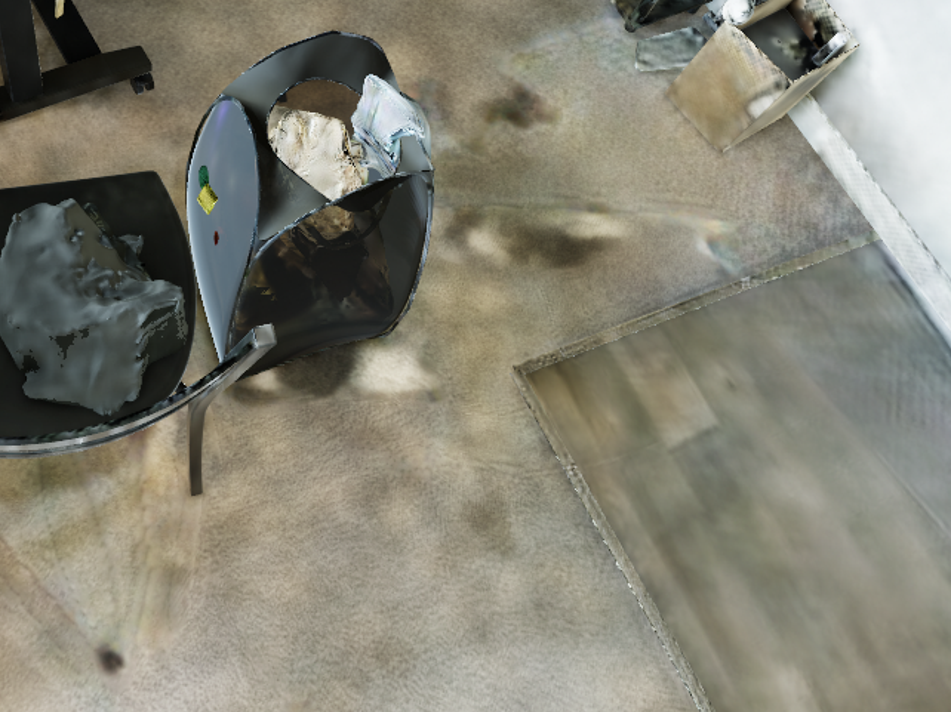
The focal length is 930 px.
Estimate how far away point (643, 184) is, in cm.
243.7
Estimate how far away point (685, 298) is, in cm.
232.3
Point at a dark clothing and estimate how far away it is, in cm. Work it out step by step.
Pixel: (82, 351)
Opposite edges: (44, 202), (129, 401)
Size in the image = √((129 - 44)² + (401 - 202)²) = 216 px
True size ≈ 33.6 cm
Depth = focal length · true size / size in the image = 930 · 33.6 / 216 = 144.7 cm
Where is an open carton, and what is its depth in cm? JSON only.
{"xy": [728, 86], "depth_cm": 239.9}
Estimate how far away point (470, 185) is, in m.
2.325
